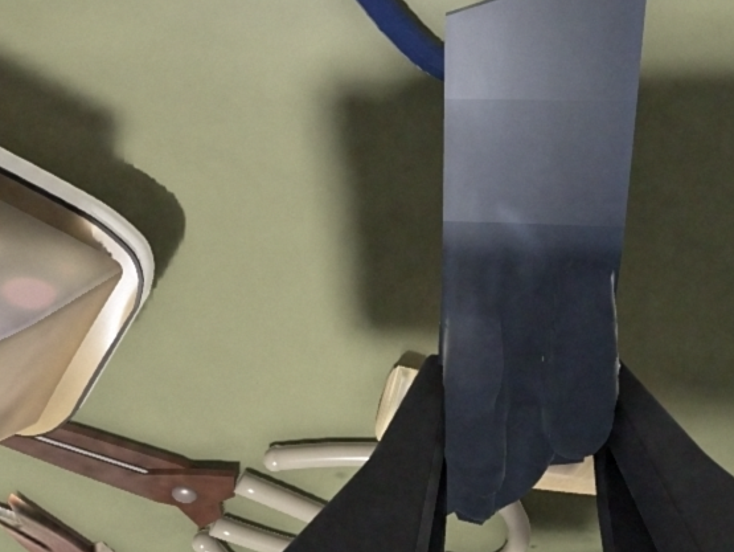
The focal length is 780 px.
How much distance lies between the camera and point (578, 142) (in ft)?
0.323

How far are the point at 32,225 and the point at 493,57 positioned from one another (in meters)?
0.112

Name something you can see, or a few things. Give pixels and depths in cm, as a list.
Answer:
- pink thread snips [61, 548]: 28.9 cm
- large scissors [179, 475]: 25.4 cm
- dark flat bar [519, 209]: 10.4 cm

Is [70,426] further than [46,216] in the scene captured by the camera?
Yes

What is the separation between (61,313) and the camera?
157 mm

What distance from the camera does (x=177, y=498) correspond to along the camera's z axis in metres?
0.259

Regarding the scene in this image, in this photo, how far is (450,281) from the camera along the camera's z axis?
11.1cm

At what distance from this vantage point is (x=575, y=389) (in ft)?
0.338

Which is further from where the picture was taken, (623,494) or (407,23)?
(407,23)

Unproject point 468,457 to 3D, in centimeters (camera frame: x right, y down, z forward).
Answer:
(1.5, 2.7, 11.4)

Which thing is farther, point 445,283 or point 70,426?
point 70,426

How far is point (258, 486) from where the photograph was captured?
256 mm

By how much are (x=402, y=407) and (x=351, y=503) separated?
2.4 centimetres

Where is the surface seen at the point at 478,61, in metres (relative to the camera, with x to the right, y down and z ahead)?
(0.014, -0.026, 0.096)

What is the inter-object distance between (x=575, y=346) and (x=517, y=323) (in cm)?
1.2

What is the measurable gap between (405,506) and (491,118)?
4.9cm

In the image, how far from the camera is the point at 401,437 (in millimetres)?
98

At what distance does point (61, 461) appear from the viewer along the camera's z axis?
254 mm
